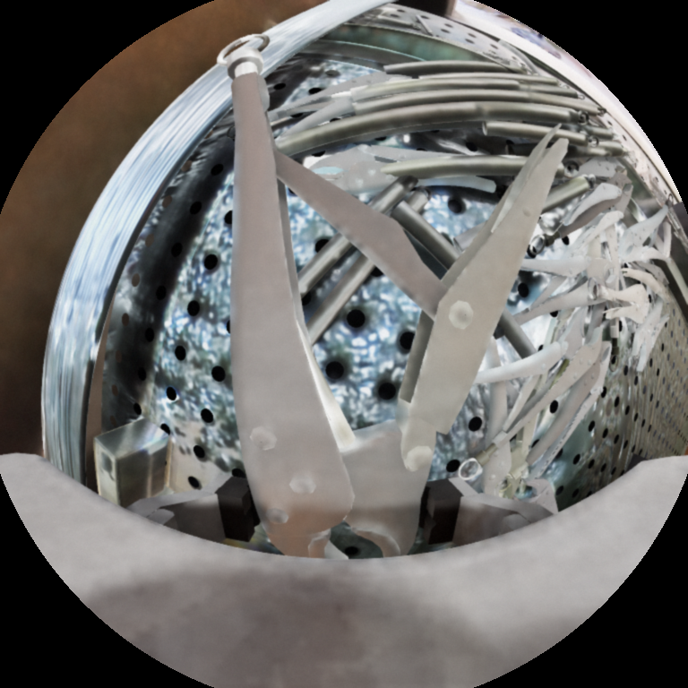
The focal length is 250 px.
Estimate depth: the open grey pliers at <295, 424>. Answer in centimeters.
I'd estimate 6.1 cm.
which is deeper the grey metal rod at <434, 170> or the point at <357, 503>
The grey metal rod at <434, 170>, it's more distant.
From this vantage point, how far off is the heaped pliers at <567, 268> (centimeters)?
That's 18.6 cm.
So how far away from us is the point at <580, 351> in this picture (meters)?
0.188 m, roughly.
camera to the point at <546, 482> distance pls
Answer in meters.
0.210 m or so.
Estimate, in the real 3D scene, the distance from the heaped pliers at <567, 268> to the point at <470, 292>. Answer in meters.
About 0.251 m, straight-line.
